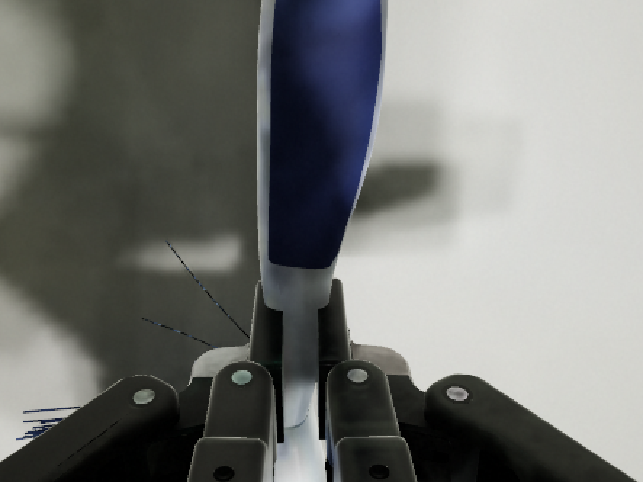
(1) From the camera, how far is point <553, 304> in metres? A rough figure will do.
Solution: 0.25m
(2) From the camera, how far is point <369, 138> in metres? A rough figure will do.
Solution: 0.15m
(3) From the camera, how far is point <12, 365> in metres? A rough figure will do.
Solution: 0.25m
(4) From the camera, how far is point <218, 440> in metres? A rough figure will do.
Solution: 0.12m
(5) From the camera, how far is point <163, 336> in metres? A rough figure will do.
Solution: 0.25m
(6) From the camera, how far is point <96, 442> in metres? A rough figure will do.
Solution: 0.13m
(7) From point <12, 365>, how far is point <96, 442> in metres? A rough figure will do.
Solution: 0.14m
